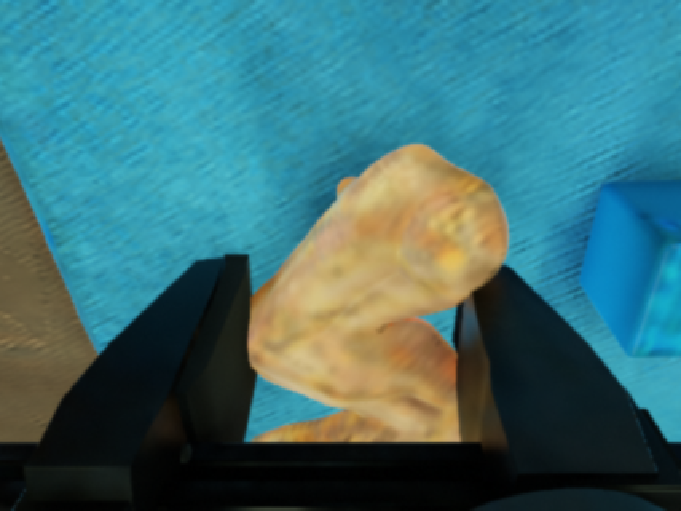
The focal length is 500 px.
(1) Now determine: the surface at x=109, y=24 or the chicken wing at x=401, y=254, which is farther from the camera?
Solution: surface at x=109, y=24
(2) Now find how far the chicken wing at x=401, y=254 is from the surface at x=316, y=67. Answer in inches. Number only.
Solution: 2
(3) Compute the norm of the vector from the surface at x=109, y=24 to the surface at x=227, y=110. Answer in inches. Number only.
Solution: 1
